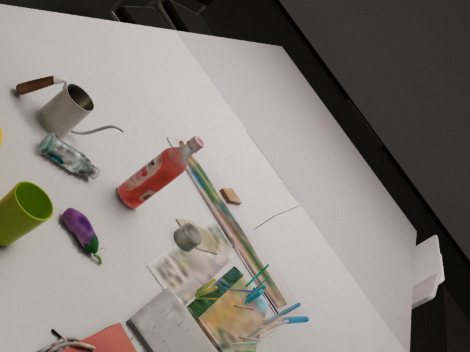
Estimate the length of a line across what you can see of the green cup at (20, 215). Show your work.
True span: about 6.9 cm
Endpoints: (6, 194), (31, 230)
Span in the image = sqrt((31 - 6)^2 + (230 - 194)^2) = 44 px
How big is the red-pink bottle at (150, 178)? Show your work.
True span: about 19.0 cm
Endpoints: (123, 200), (189, 148)
Span in the image = sqrt((189 - 123)^2 + (200 - 148)^2) = 84 px
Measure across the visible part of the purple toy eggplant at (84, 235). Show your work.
True span: about 3.4 cm
Endpoints: (79, 240), (93, 229)
Span in the image = sqrt((93 - 79)^2 + (240 - 229)^2) = 18 px
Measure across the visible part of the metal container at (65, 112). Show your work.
True span: about 11.6 cm
Endpoints: (48, 130), (86, 92)
Span in the image = sqrt((86 - 48)^2 + (130 - 92)^2) = 54 px
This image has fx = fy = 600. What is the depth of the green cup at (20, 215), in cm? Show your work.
Depth = focal length * true span / span in the image = 600 * 6.9 / 44 = 94.1 cm
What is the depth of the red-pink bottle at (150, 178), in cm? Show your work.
Depth = focal length * true span / span in the image = 600 * 19.0 / 84 = 135.7 cm
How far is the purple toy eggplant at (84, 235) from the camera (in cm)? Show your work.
Depth = focal length * true span / span in the image = 600 * 3.4 / 18 = 113.3 cm
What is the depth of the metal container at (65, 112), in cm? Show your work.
Depth = focal length * true span / span in the image = 600 * 11.6 / 54 = 128.9 cm
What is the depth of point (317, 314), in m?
1.811
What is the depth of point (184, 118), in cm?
189.1
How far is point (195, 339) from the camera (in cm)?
120.7
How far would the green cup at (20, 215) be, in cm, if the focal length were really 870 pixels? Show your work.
Depth = focal length * true span / span in the image = 870 * 6.9 / 44 = 136.4 cm
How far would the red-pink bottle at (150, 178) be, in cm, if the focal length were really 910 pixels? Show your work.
Depth = focal length * true span / span in the image = 910 * 19.0 / 84 = 205.8 cm
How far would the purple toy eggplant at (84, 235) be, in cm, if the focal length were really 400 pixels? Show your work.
Depth = focal length * true span / span in the image = 400 * 3.4 / 18 = 75.6 cm
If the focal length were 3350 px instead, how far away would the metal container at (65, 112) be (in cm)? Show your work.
Depth = focal length * true span / span in the image = 3350 * 11.6 / 54 = 719.6 cm
